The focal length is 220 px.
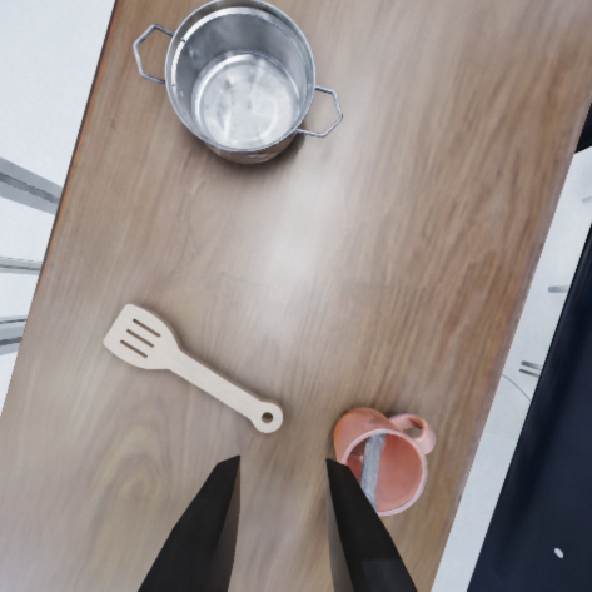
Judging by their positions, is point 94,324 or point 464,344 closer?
point 94,324

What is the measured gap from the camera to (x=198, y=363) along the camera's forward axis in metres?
0.169

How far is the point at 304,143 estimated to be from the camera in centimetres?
18.3

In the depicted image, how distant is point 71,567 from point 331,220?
0.364 metres

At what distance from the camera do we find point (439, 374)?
195 millimetres

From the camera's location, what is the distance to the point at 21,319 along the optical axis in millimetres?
291

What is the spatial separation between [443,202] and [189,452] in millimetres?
299

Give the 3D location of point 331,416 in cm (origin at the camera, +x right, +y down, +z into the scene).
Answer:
(2.9, 10.3, 18.8)

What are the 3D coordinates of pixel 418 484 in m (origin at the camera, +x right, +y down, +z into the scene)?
(0.082, 0.128, 0.150)

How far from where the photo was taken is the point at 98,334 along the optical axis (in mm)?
172

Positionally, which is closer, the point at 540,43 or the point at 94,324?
the point at 94,324

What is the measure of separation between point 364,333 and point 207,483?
14.9 centimetres

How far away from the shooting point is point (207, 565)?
0.167 ft

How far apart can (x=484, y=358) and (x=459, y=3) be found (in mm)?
293

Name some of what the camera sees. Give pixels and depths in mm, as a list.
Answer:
- wooden spatula (147, 346): 166 mm
- silver pot (214, 81): 174 mm

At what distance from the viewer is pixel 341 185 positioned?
18.6cm

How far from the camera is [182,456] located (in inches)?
7.03
